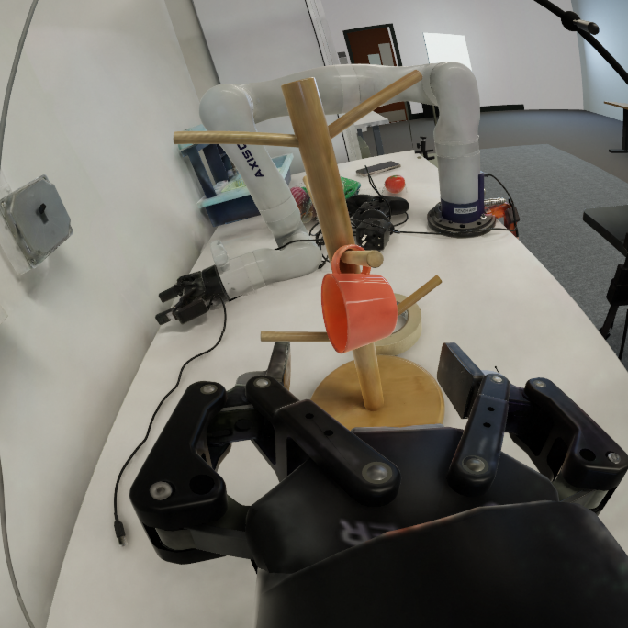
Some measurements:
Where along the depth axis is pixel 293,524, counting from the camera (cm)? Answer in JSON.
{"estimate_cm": 6.3}
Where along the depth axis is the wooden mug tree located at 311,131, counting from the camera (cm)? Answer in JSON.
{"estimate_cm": 18.9}
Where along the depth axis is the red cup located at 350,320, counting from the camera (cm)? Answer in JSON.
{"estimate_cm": 21.3}
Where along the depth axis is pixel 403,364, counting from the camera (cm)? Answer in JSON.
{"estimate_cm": 41.2}
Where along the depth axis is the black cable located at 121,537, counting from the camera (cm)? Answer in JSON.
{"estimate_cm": 29.7}
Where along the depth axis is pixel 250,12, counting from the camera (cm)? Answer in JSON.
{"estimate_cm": 89.5}
